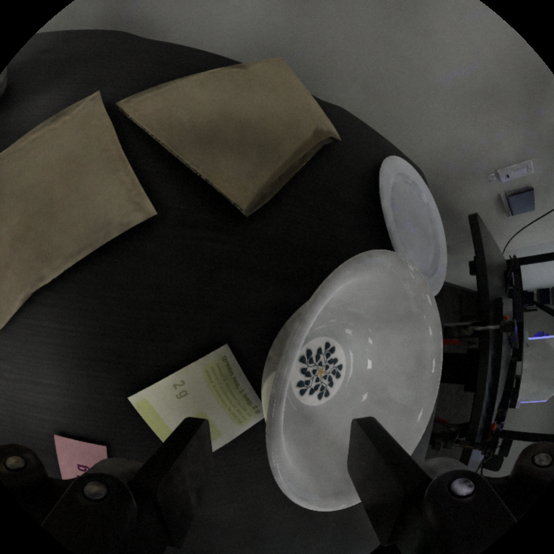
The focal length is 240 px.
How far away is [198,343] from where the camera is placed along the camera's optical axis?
0.400 feet

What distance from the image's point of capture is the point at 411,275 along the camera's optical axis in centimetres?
12.5

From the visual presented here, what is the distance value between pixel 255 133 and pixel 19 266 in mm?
164

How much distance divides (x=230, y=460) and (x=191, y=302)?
0.106 meters

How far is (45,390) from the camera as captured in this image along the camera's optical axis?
72 millimetres

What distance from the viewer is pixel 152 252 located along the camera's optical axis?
4.52 inches

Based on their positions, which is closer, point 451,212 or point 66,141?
point 66,141

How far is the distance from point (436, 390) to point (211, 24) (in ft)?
1.508

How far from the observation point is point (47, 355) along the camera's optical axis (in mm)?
77

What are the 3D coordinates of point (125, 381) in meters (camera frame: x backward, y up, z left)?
(-0.098, -0.055, 0.080)

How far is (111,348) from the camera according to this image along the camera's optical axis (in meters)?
0.097

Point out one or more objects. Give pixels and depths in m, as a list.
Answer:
- folded brown paper (262, 142): 0.138 m
- white bowl (347, 356): 0.167 m

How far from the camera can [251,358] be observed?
137mm

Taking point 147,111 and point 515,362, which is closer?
point 147,111

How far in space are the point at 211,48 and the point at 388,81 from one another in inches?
10.63

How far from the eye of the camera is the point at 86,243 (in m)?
0.090

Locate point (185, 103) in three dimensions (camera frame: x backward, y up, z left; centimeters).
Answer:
(-11.9, 11.5, 6.0)

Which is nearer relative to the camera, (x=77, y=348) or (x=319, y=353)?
(x=77, y=348)
